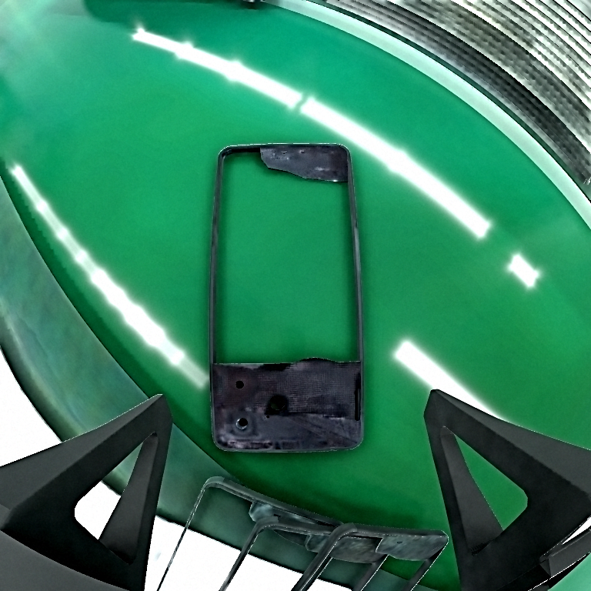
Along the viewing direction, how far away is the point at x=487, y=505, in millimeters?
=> Roughly 70 mm from the viewpoint.
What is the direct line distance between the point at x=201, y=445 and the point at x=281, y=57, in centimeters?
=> Somewhere around 26.9 cm.
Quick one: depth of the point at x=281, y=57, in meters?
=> 0.183 m or so.
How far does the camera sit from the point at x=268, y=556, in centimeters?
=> The camera is 12.5 cm from the point at x=268, y=556.
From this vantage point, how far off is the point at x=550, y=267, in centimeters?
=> The point at x=550, y=267 sits about 16.3 cm away.
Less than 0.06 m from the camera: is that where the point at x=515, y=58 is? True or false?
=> false
